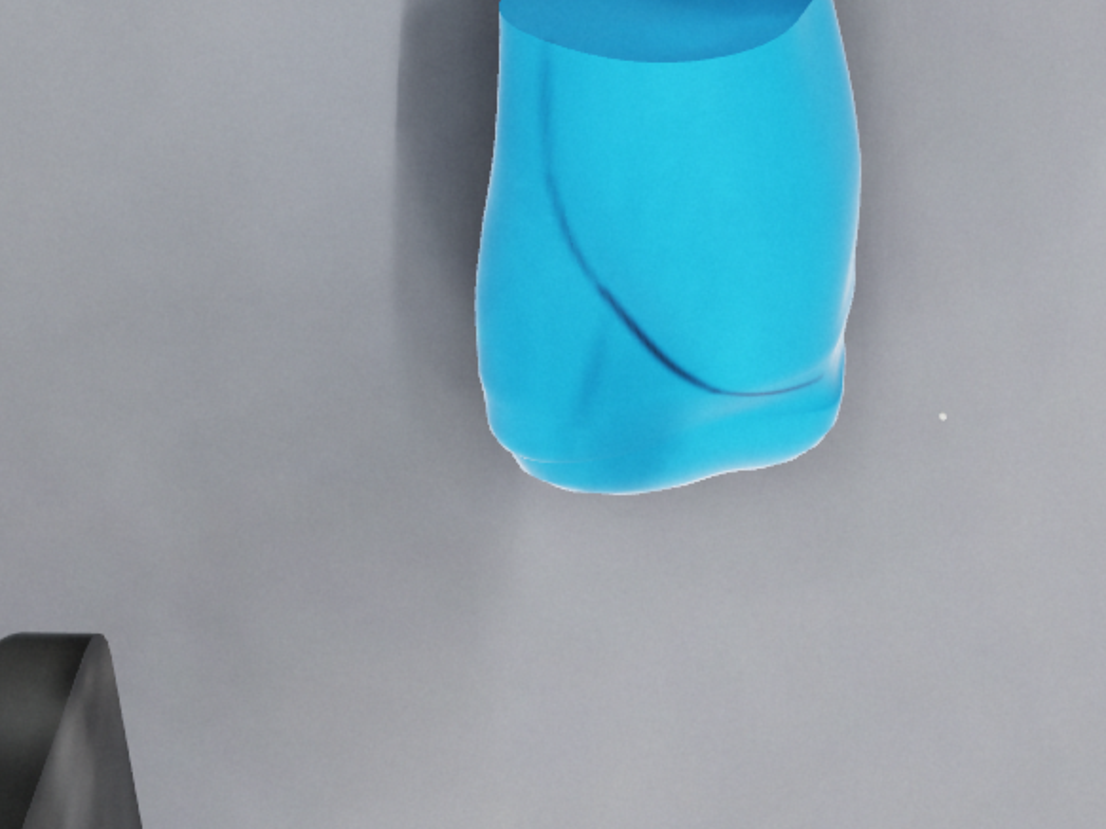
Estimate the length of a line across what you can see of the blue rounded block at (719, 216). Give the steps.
True size ~ 3.1 cm
Endpoints: (485, 203), (857, 225)
Size in pixels = sqrt((857 - 485)**2 + (225 - 203)**2) = 373 px
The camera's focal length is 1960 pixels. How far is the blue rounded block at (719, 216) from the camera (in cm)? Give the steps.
Depth = focal length * true size / size in pixels = 1960 * 3.1 / 373 = 16.3 cm
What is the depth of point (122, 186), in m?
0.18
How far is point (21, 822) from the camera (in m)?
0.10
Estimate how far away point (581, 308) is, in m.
0.16
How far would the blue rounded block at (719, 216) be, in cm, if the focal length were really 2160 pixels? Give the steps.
Depth = focal length * true size / size in pixels = 2160 * 3.1 / 373 = 18.0 cm
